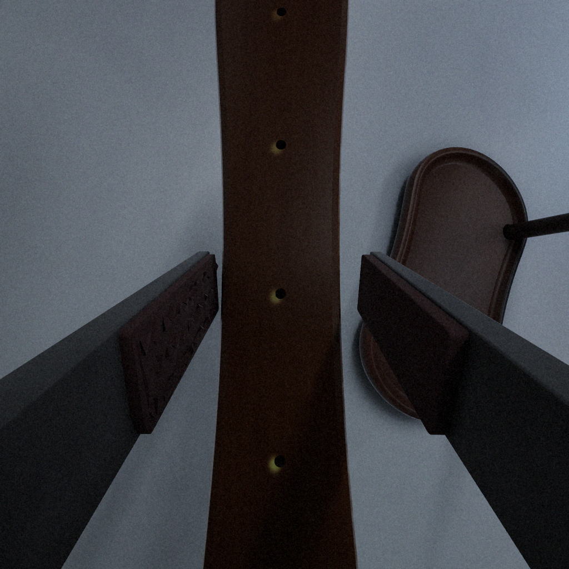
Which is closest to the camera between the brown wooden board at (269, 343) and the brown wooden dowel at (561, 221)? the brown wooden board
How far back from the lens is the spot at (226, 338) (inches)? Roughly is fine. 3 inches
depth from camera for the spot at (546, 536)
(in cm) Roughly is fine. 3 centimeters
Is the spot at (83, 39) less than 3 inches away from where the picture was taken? no
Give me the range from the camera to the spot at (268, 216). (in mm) 90 millimeters
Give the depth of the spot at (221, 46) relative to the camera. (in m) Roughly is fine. 0.10 meters
